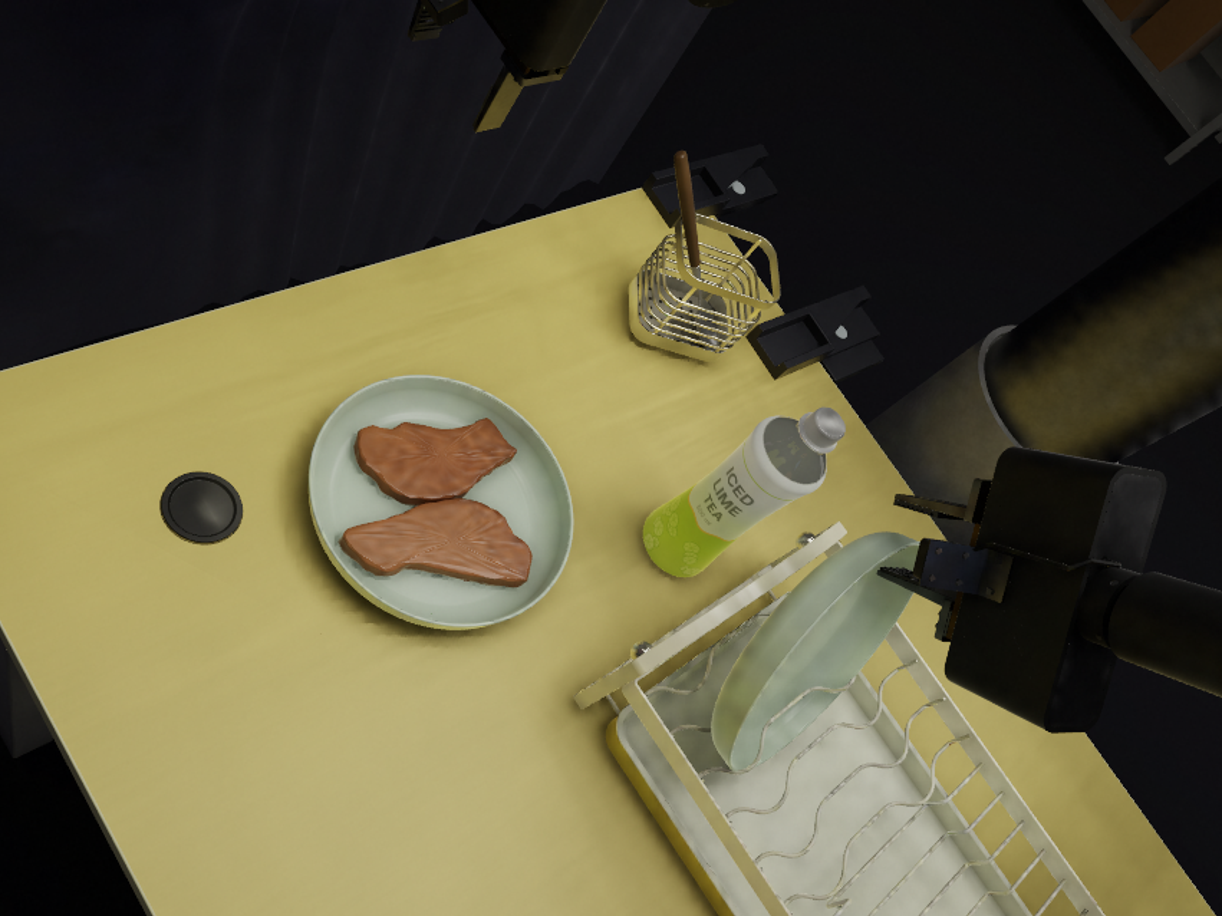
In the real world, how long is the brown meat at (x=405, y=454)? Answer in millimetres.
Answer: 122
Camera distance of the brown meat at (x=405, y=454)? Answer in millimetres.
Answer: 771
